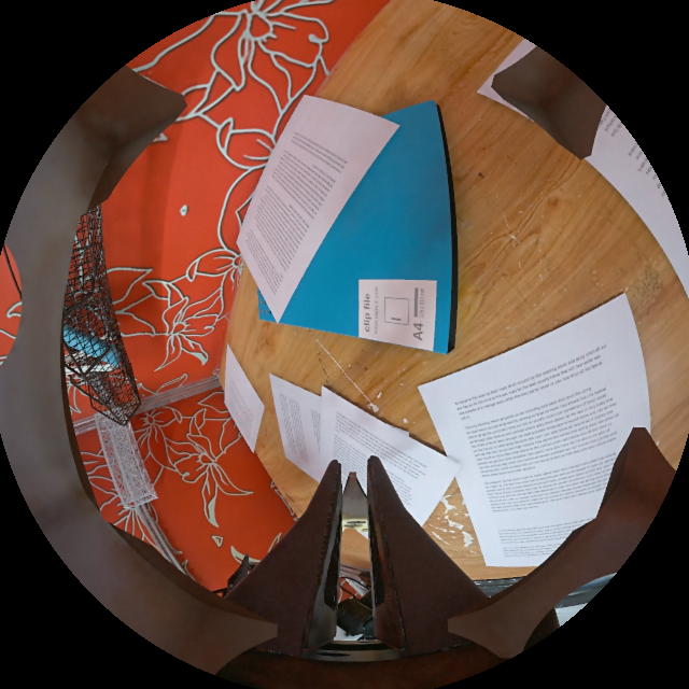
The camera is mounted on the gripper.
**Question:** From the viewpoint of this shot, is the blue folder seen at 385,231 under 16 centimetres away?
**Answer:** No.

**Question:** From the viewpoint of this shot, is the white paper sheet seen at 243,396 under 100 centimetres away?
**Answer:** Yes.

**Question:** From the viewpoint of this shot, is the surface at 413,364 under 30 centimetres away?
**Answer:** Yes.

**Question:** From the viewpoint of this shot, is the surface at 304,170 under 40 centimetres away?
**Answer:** Yes.

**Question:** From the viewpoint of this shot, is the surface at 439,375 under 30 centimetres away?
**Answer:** Yes.

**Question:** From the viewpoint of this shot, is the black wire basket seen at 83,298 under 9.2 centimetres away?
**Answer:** No.

